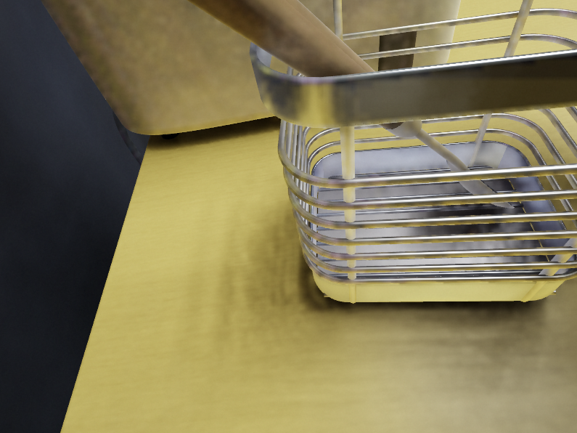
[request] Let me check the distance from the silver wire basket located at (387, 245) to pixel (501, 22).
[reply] 235 millimeters
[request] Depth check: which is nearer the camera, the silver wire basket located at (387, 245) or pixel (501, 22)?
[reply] The silver wire basket located at (387, 245)
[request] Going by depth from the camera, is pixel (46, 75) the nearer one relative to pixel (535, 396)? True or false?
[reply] False
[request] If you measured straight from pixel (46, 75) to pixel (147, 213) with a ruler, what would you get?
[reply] 401 millimeters
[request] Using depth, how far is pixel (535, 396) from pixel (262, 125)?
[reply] 193 millimeters
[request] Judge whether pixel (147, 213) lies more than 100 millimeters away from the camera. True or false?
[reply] True
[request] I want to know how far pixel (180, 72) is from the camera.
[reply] 180 millimeters
